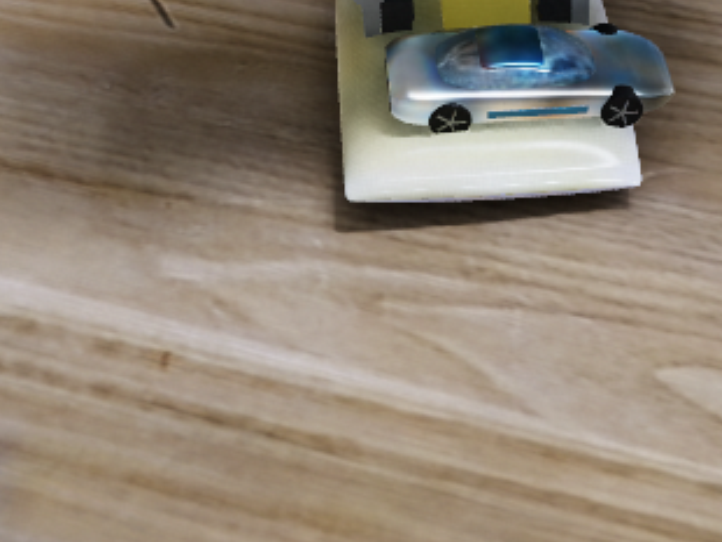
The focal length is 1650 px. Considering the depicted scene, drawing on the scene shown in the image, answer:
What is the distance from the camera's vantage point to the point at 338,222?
434 mm

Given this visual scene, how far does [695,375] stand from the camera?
39.0 centimetres

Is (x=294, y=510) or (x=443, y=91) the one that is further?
(x=443, y=91)

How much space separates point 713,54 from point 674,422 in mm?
133

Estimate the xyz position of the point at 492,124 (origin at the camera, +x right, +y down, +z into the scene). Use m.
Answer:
(0.035, -0.039, 0.433)

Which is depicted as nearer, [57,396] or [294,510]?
[294,510]

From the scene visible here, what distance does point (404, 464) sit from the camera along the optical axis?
380mm

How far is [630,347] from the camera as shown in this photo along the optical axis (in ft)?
1.304

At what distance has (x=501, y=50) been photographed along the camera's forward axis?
429 mm

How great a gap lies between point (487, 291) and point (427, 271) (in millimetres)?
17

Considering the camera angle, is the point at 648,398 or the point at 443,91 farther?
the point at 443,91

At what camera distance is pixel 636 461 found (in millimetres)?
375

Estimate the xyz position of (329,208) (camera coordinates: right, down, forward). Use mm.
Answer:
(-8, -17, 438)

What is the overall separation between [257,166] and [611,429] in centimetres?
12.9

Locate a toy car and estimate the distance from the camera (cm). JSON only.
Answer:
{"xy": [473, 70], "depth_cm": 42.7}

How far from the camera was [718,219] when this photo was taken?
423 mm

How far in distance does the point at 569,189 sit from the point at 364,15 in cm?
8.1

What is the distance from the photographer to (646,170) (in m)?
0.438
